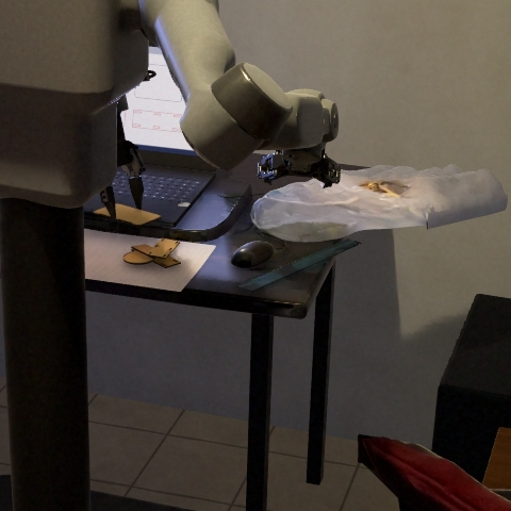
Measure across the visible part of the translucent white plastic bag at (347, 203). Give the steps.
Actual span ~ 50.1 cm
Edges: (250, 214), (502, 186)
Apparent span = sqrt((502 - 250)**2 + (214 - 186)**2) = 254 px
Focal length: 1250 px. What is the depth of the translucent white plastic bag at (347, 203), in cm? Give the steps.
Distance from the camera = focal length * actual span / apparent span = 1250 * 50.1 / 254 = 246.6 cm
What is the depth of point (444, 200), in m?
2.38
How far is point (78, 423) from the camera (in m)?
2.03
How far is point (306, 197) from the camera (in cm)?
238.0
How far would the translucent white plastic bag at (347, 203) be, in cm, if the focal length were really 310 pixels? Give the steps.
Distance from the camera = focal length * actual span / apparent span = 310 * 50.1 / 254 = 61.1 cm
